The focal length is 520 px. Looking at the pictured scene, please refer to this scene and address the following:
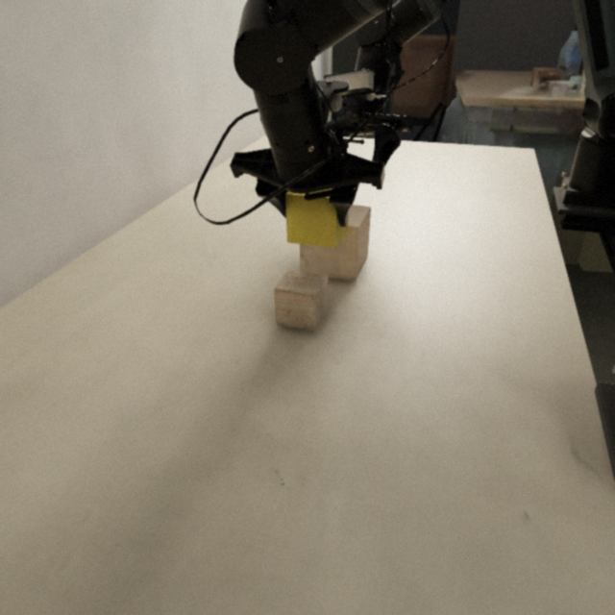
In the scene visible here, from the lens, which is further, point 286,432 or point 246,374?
point 246,374

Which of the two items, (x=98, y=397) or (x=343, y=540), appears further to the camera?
(x=98, y=397)

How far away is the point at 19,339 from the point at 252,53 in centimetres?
42.2

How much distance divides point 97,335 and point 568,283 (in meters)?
0.60

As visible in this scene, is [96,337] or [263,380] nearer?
[263,380]

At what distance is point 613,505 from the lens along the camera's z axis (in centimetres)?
39.9

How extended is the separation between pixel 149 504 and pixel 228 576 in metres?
0.09

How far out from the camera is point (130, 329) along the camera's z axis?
614 millimetres

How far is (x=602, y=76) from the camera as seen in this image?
78.9 cm

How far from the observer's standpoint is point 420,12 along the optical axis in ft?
2.56

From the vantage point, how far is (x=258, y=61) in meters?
0.40

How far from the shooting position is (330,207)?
579 millimetres

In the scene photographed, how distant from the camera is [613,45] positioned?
769mm

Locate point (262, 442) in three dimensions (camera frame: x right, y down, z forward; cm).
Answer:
(-3.9, 11.9, 45.9)

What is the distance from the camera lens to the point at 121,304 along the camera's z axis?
0.66 metres

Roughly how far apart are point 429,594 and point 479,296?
0.41 meters

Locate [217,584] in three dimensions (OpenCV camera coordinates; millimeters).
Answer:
(-60, 186, 349)
